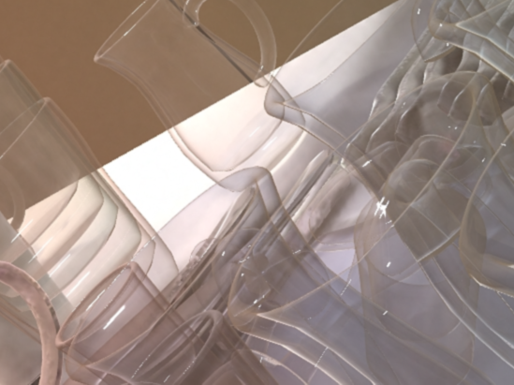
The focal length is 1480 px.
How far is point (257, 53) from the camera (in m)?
2.230
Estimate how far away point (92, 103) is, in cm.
206.8
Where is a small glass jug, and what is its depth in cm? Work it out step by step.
Pixel: (223, 91)
Edge pixels: (145, 0), (290, 150)
Apparent span = sqrt((290 - 145)^2 + (150 - 0)^2) = 209 px
Real span: about 9.4 cm
Depth = focal length * real span / apparent span = 1480 * 9.4 / 209 = 66.6 cm
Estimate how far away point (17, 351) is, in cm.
66.1
